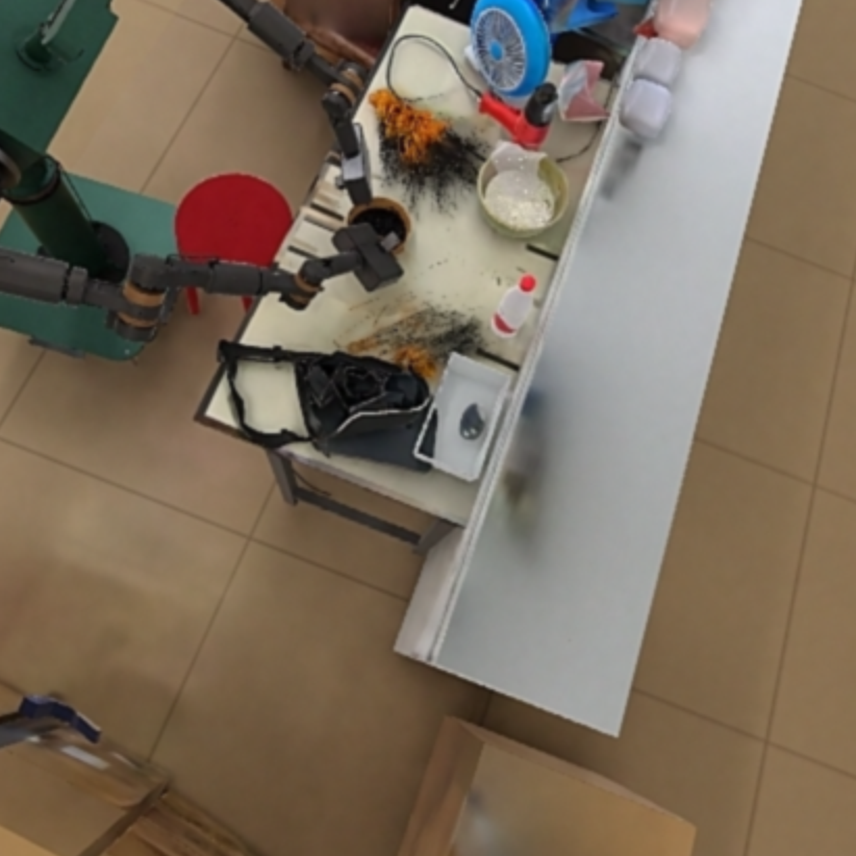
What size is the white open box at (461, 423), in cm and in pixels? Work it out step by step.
True size ≈ 23.7 cm
Edge pixels: (443, 470), (484, 364)
Size in pixels = √((484 − 443)² + (470 − 364)²) = 114 px
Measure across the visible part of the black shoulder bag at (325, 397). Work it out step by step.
True size ≈ 20.2 cm
Edge pixels: (319, 451), (331, 354)
Size in pixels = √((331 − 319)² + (451 − 354)²) = 98 px
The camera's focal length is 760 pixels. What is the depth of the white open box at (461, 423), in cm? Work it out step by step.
Depth = focal length × true size / size in pixels = 760 × 23.7 / 114 = 158.0 cm
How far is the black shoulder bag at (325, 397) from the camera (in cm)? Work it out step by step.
Depth = focal length × true size / size in pixels = 760 × 20.2 / 98 = 156.7 cm
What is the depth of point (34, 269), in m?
1.212
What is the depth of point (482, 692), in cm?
214.2
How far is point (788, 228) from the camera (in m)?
2.789
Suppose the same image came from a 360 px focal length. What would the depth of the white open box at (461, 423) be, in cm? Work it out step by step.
Depth = focal length × true size / size in pixels = 360 × 23.7 / 114 = 74.8 cm
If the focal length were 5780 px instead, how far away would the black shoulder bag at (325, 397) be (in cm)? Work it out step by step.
Depth = focal length × true size / size in pixels = 5780 × 20.2 / 98 = 1191.4 cm
